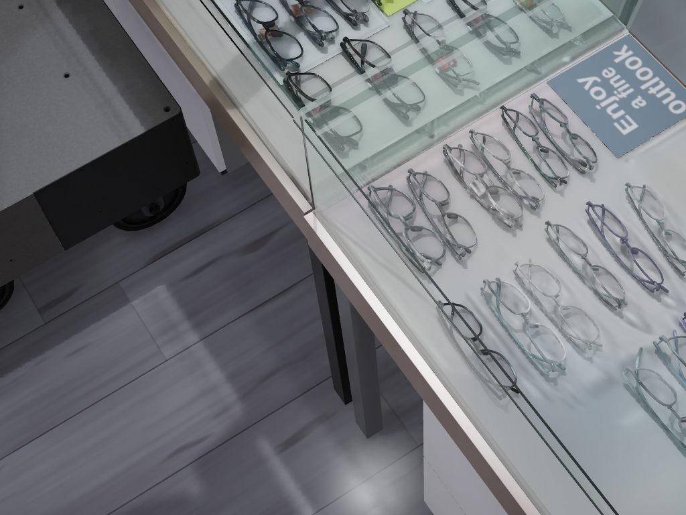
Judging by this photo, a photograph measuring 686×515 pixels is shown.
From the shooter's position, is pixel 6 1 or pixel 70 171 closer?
pixel 70 171

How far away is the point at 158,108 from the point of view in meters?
1.963

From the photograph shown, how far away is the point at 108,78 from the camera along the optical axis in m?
2.000

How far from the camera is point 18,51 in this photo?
2.042 m

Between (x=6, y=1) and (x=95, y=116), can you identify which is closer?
(x=95, y=116)

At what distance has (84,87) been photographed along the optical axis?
1995mm

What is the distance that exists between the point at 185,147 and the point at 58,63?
10.28 inches

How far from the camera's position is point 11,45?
2.048m

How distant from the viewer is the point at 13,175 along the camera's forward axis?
1916 millimetres

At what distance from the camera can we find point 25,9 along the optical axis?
2.087m

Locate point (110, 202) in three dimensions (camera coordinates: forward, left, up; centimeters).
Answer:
(203.4, 40.4, 9.5)

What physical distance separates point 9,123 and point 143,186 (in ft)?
0.822

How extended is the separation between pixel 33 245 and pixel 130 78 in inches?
13.03

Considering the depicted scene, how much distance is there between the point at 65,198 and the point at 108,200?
0.094 meters

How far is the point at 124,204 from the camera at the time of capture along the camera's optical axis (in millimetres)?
2060

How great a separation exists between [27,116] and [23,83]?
71 mm

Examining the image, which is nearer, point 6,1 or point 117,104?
point 117,104

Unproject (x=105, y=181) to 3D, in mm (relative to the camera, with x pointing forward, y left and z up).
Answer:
(1980, 402, 129)

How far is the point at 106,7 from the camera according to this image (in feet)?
6.816

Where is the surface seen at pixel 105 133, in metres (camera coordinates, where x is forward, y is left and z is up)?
(1.946, 0.395, 0.207)

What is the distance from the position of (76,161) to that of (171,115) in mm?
175
